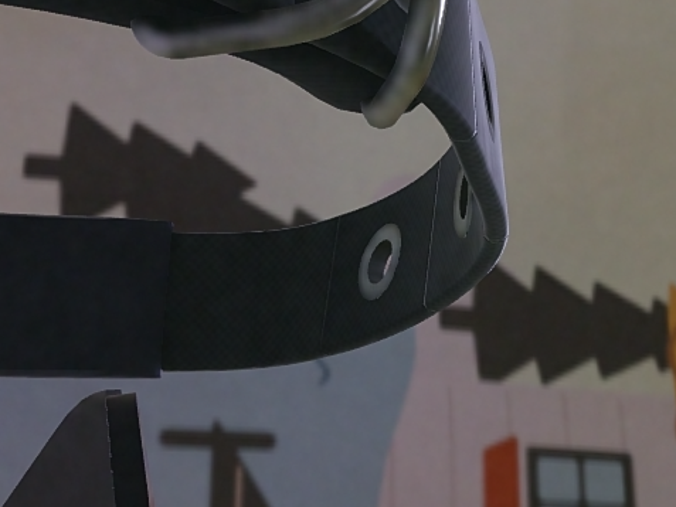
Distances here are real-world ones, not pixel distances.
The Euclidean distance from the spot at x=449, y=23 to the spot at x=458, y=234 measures 5 centimetres.
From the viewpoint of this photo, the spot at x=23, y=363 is 21 centimetres away.
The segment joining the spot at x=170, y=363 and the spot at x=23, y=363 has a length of 2 centimetres.
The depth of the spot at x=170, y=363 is 21 centimetres.
